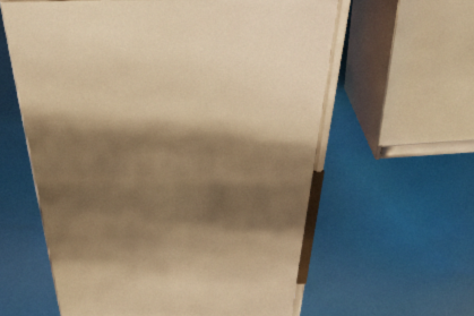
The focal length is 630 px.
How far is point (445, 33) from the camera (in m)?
0.240
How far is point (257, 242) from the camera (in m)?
0.135
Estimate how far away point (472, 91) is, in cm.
25.5
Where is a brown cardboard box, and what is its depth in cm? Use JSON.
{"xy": [178, 282], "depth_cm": 14.2}
